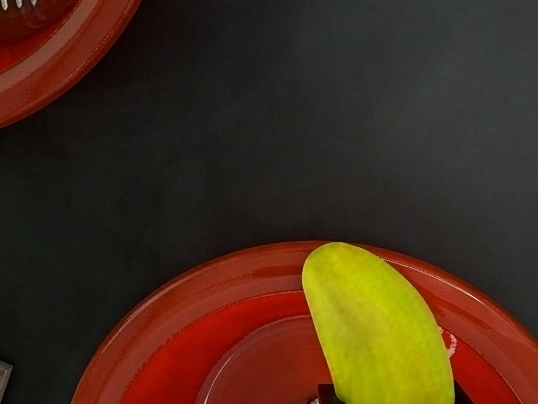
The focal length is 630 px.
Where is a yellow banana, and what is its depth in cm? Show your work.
Pixel: (364, 364)
Edge pixels: (321, 345), (431, 310)
Span in the image = sqrt((431 - 321)^2 + (345 - 310)^2) = 115 px
Actual span ≈ 2.7 cm
Distance from the camera = focal length * actual span / span in the image = 630 * 2.7 / 115 = 14.8 cm
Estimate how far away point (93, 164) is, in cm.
25.2
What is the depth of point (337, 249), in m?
0.152
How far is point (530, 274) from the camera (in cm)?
24.1
